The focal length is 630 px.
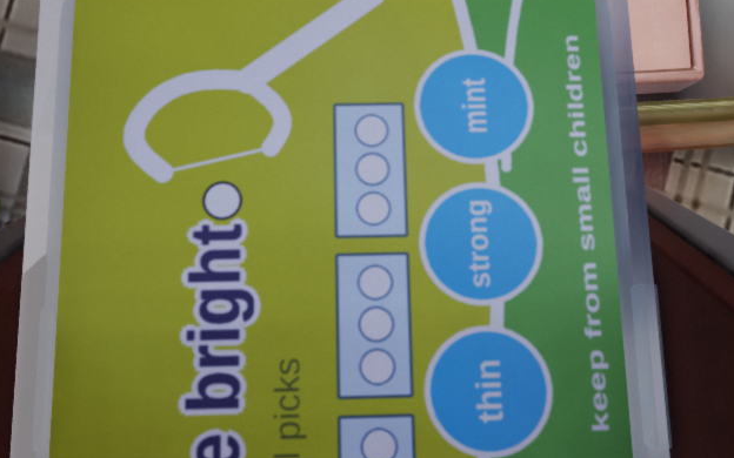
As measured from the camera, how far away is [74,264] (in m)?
0.05

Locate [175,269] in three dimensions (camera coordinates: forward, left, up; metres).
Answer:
(0.052, 0.016, -0.003)

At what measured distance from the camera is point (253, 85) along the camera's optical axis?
5.5cm

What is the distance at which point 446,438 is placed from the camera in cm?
5.0

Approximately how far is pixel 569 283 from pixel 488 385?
11mm

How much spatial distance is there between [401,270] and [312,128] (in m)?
0.01

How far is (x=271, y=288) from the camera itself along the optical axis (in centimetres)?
5.2

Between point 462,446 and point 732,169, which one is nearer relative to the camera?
point 462,446

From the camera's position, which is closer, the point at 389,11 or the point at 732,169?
the point at 389,11

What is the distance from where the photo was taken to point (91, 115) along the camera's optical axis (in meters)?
0.05

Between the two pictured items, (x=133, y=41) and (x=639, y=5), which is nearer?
(x=133, y=41)

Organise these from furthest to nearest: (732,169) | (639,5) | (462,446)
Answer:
1. (732,169)
2. (639,5)
3. (462,446)

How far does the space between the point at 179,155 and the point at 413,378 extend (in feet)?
0.09

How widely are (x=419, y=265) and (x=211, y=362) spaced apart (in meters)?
0.02

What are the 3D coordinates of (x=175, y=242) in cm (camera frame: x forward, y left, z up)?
(5.2, 1.6, -0.1)

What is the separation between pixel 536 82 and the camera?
0.06 meters

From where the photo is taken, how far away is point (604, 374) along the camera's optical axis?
5.1cm

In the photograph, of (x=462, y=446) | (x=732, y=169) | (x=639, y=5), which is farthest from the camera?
(x=732, y=169)

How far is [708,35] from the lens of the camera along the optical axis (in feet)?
0.59

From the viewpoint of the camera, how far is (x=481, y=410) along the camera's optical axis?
0.05 meters

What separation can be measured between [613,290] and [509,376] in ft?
0.04

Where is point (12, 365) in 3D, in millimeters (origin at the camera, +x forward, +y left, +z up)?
(51, 28, -11)
